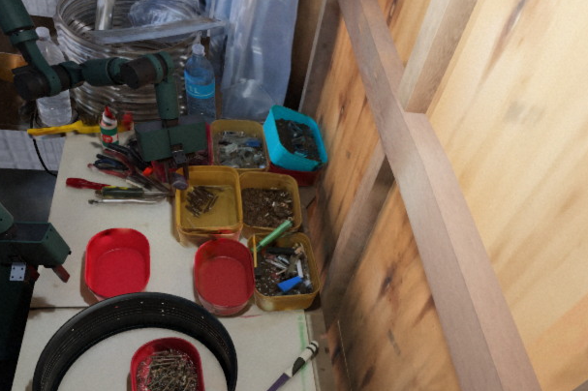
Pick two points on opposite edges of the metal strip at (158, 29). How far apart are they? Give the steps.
Real span ~ 37.1 cm
Edge pixels: (91, 38), (225, 22)
Apparent span = sqrt((225 - 91)**2 + (38 - 22)**2) = 135 px
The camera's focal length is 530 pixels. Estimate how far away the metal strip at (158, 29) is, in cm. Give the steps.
Distance from the camera = focal length * real span / apparent span = 530 * 37.1 / 135 = 145.7 cm
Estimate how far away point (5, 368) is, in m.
1.51
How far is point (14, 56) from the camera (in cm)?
154.5
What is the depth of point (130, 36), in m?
1.43
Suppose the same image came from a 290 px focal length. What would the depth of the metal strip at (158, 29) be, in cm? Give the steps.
Distance from the camera = focal length * real span / apparent span = 290 * 37.1 / 135 = 79.7 cm
